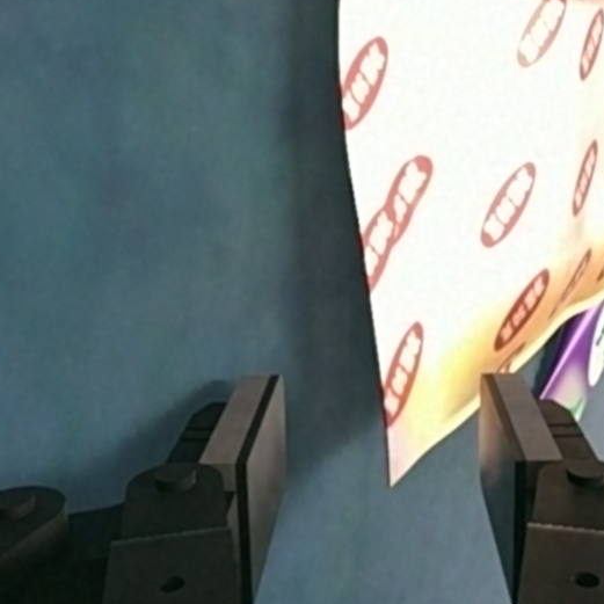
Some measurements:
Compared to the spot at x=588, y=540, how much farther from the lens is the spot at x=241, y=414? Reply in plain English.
5.0 cm farther.

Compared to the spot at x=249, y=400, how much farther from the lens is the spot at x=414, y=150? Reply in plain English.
3.0 cm farther.

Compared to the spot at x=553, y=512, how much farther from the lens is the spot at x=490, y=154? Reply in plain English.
7.7 cm farther.

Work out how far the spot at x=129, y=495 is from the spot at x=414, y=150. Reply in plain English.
Best guess: 9.2 cm.

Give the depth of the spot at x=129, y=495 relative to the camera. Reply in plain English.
Roughly 11.3 cm.

